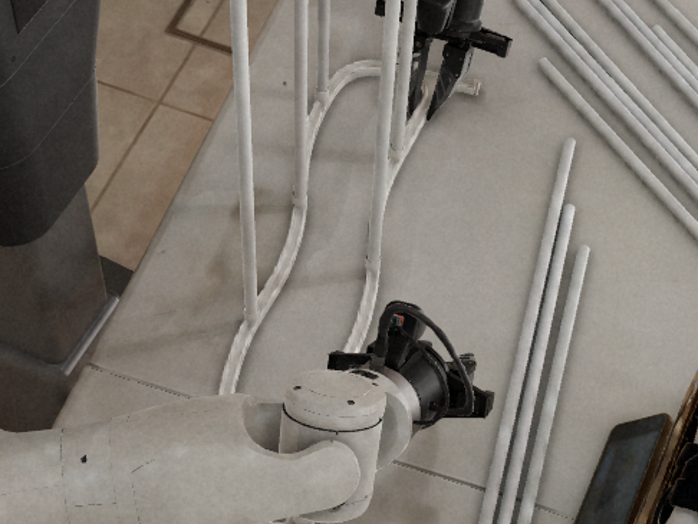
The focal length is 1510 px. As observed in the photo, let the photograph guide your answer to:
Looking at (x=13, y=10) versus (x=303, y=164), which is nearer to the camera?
(x=13, y=10)

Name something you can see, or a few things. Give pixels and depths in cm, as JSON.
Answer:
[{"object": "loose white pole", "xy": [593, 66], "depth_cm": 168.1}]

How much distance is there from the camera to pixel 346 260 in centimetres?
153.5

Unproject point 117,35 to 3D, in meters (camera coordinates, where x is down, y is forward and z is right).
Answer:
(-0.389, 2.645, -0.396)

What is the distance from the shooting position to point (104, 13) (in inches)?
105.20

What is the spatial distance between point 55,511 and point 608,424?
1.868 ft

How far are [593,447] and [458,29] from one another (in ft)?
1.494

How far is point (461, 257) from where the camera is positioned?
1.541 meters

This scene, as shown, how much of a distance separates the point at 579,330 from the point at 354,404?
0.451 metres

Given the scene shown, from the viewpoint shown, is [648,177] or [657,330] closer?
[657,330]

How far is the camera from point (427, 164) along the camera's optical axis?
1.609 meters

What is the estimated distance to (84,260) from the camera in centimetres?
150.4

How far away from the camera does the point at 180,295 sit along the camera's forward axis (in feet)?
4.939

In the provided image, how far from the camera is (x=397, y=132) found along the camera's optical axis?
1562 millimetres

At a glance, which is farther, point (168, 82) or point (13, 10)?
point (168, 82)

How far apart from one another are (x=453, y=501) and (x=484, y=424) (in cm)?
8.8

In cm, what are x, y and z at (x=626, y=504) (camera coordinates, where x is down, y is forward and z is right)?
(21.5, 132.3, 24.6)

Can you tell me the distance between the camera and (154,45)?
2.635 m
